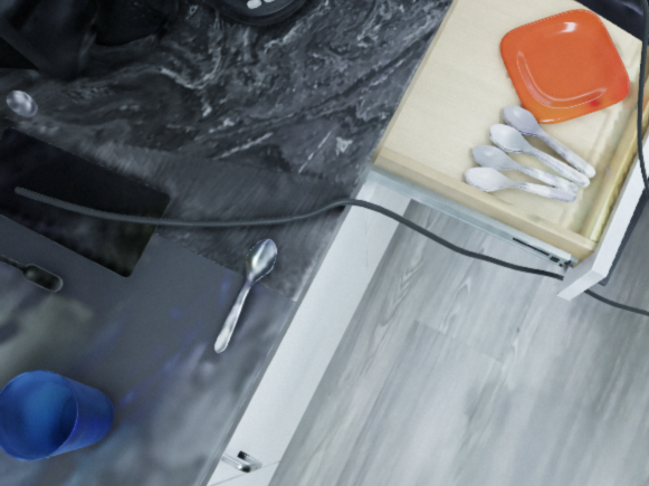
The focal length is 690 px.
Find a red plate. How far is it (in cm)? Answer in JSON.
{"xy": [571, 47], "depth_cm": 98.3}
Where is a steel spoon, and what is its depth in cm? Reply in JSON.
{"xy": [261, 249], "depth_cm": 76.3}
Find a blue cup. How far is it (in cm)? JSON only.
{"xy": [43, 413], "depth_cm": 69.7}
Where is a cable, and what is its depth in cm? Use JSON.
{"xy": [297, 217], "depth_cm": 76.8}
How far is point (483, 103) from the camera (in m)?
0.97
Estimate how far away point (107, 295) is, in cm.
75.9
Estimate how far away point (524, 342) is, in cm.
159.6
